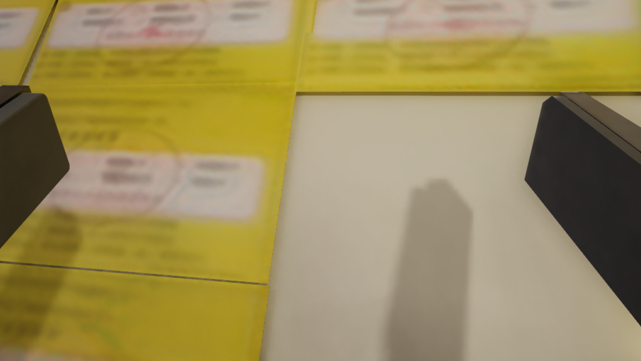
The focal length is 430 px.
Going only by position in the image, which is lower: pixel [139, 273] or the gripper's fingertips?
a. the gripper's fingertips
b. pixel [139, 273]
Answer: b. pixel [139, 273]
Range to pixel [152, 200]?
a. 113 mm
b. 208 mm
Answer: a. 113 mm
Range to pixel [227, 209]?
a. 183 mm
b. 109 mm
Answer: b. 109 mm
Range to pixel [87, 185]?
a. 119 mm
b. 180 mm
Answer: a. 119 mm
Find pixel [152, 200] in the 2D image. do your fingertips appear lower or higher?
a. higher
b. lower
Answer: a. higher
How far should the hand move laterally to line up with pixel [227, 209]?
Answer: left: 19 mm
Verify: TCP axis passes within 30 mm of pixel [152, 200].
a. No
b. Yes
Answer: a. No
